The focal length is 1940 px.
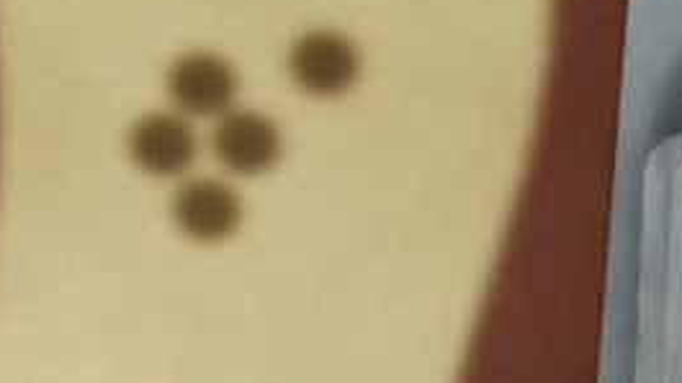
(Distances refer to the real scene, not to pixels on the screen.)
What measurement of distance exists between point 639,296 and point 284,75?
0.411 ft

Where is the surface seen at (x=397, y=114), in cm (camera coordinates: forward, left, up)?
(13.2, -0.4, 0.5)

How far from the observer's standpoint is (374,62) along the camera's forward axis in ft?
0.430

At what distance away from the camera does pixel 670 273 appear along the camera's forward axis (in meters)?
0.235

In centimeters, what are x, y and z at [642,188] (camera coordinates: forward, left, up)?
(24.7, -3.8, 0.0)

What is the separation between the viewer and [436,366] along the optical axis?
0.445 ft

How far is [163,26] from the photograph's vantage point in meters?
0.130

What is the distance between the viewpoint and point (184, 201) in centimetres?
13.2

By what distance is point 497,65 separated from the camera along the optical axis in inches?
5.18

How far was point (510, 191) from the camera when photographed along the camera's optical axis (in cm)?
13.3

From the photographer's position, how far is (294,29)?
0.130m

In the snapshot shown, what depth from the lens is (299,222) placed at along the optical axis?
13.3 centimetres

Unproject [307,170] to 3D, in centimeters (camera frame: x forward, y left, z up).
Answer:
(13.2, 0.2, 0.1)
